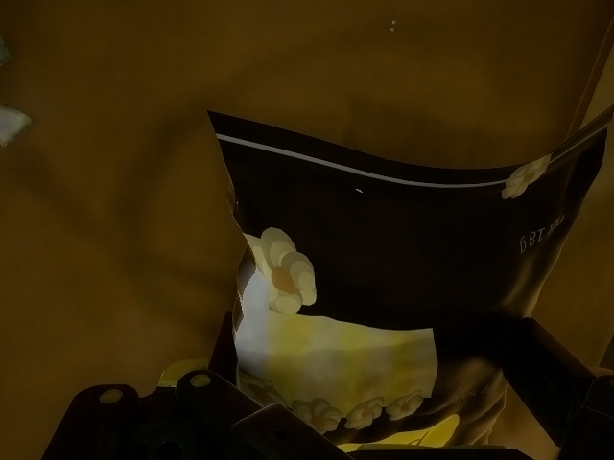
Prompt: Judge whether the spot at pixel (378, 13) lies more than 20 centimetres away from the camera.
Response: No

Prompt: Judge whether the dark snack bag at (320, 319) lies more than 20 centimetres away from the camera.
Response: No

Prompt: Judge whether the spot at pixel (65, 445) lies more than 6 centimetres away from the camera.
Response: Yes

